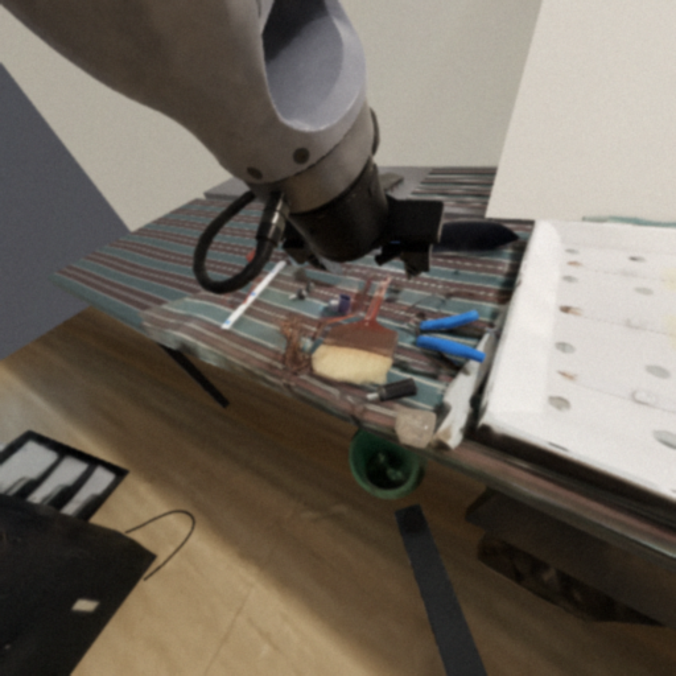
### How far away does the black curved sheet seen at [478, 230] sit from the point where this was shot, in inches? Reply in plain English.
The camera sees the black curved sheet seen at [478, 230] at a depth of 17.6 inches.

### How far is the spot at [564, 577] located from the black curved sheet seen at [478, 230], in inches? Reply in plain English.
A string stretched from the spot at [564, 577] to the black curved sheet seen at [478, 230] would measure 36.8 inches.

### camera to the blue-handled pliers seen at [477, 357] longer than camera to the white strip seen at [236, 314]?
no

### Quick one: depth of the translucent beige scrap seen at [407, 428], in inches? Reply in plain English.
The depth at the translucent beige scrap seen at [407, 428] is 10.6 inches.

### Distance, the spot at [611, 262] to the wide flat paintbrush seen at [361, 347], in inches? Reply in plain English.
The straight-line distance between the spot at [611, 262] and the wide flat paintbrush seen at [361, 347] is 15.8 inches.

